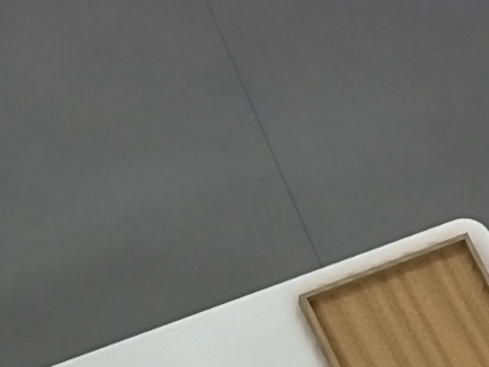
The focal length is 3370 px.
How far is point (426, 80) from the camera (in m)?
5.81
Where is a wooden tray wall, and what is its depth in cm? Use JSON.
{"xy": [352, 282], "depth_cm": 473.4}
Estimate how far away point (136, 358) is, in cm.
470.2
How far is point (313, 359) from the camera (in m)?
4.71
